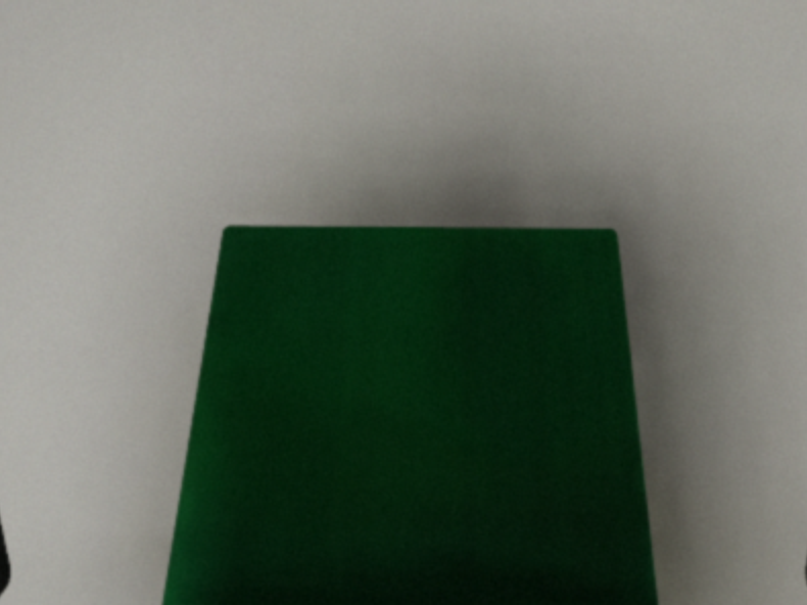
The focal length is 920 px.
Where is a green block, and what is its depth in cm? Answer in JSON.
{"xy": [475, 383], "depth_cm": 10.4}
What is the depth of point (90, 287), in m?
0.235
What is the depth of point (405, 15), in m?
0.287
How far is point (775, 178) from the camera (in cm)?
25.4
